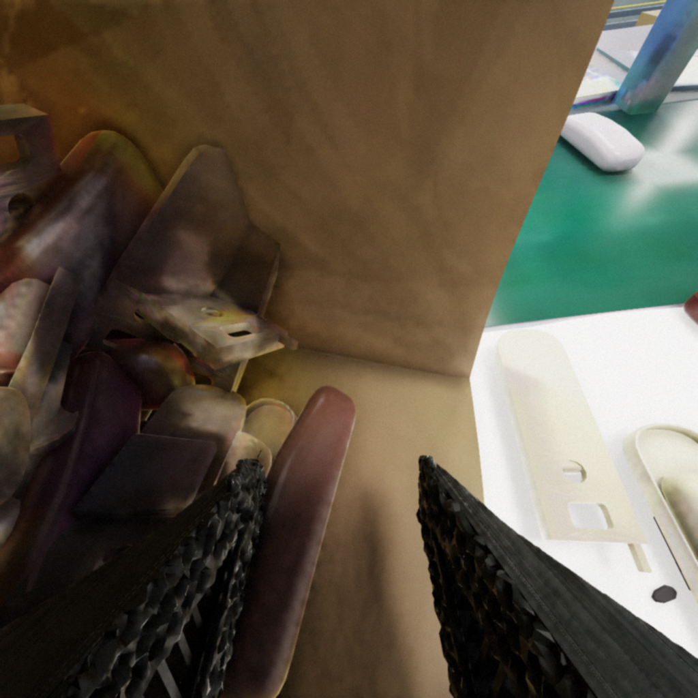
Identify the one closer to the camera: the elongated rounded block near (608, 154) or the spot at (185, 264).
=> It's the spot at (185, 264).
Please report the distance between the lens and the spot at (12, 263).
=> 98 mm from the camera.
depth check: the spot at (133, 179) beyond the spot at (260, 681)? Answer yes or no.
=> yes
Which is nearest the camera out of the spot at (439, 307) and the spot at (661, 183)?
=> The spot at (439, 307) is in front.
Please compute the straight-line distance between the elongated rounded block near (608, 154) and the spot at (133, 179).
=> Looks like 375 mm.
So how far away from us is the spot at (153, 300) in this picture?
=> It's about 120 mm away.
